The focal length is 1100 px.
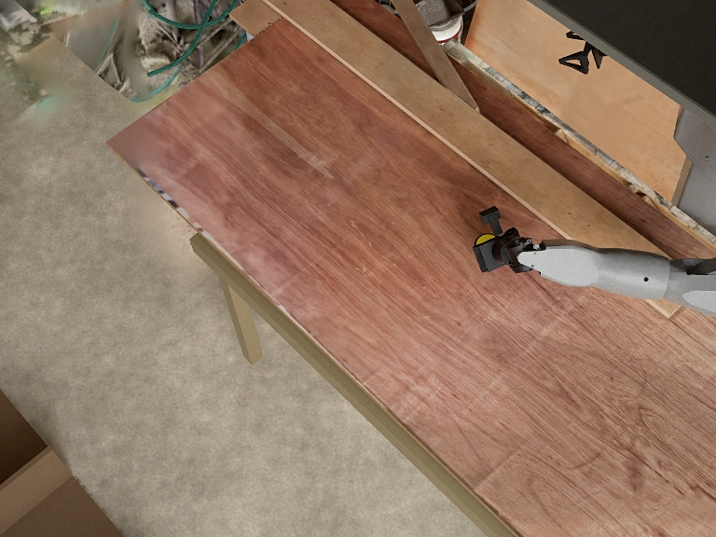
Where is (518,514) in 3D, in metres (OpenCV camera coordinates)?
(0.344, 0.526, 2.347)

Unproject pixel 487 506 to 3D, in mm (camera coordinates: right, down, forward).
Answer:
(278, 513, 2362)

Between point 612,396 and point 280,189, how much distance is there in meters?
0.98

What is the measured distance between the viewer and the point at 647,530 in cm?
231.4

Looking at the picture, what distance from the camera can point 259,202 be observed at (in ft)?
9.18

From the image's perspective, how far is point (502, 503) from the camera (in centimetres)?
236.0

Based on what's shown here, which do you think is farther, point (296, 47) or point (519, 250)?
point (296, 47)

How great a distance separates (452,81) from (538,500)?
116.9cm

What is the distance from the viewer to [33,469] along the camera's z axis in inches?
119.65

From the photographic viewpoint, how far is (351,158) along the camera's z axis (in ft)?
9.37

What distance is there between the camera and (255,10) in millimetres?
3144

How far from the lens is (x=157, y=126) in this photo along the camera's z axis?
2944 millimetres

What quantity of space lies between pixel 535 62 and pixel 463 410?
5.504ft

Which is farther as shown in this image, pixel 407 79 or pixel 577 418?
pixel 407 79

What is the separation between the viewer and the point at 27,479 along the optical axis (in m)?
3.05

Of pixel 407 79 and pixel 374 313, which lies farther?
pixel 407 79

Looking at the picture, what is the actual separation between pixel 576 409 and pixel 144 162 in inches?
50.46
